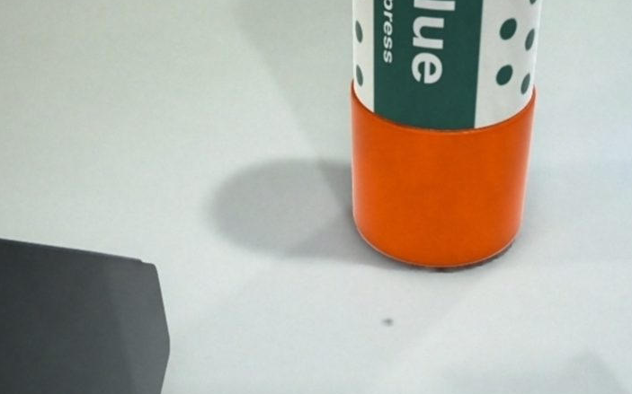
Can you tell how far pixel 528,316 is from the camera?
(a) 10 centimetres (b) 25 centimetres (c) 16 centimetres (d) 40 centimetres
c
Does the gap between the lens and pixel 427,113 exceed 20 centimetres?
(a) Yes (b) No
b
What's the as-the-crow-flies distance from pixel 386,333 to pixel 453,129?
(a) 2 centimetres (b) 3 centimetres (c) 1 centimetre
b
